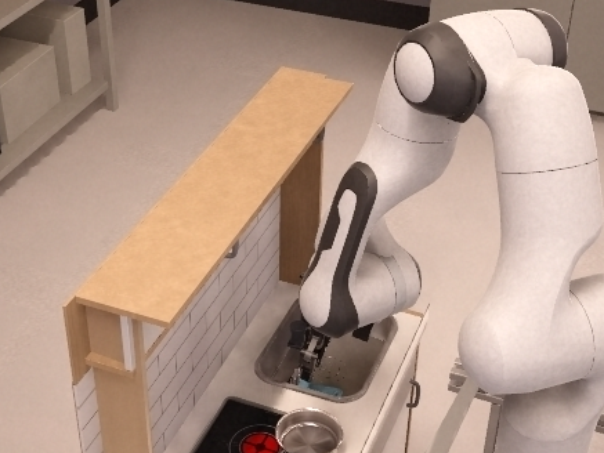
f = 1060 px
### Range to the silver pot at pixel (317, 437), in m?
about 1.60 metres

### Range to point (68, 334), in m?
about 1.21 metres

### Range to point (51, 39), in m?
about 3.28 metres

### Range to point (83, 316), in m?
about 1.23 metres

### Range to point (4, 156), in m?
about 3.05 metres

### Range to point (311, 296), in m?
about 1.43 metres

### How far is point (119, 246) from me, looking through this camera, in m?
about 1.28 metres

### Camera distance of point (180, 420), in m?
about 1.61 metres

